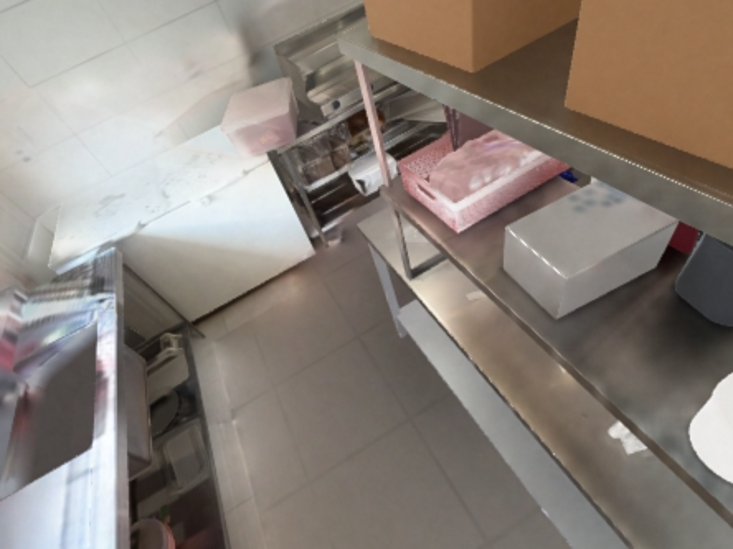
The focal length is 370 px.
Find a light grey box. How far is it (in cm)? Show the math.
Position in the image: (572, 239)
Opposite edges: (565, 196), (613, 289)
Apparent size = sqrt((613 - 565)^2 + (289 - 196)^2) = 105 px
True size ≈ 18.3 cm
Depth = focal length * true size / apparent size = 370 * 18.3 / 105 = 64.5 cm
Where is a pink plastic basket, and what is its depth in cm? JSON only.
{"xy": [471, 208], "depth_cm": 81.1}
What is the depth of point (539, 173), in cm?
84.0
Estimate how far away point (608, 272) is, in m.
0.61
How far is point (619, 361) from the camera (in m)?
0.59
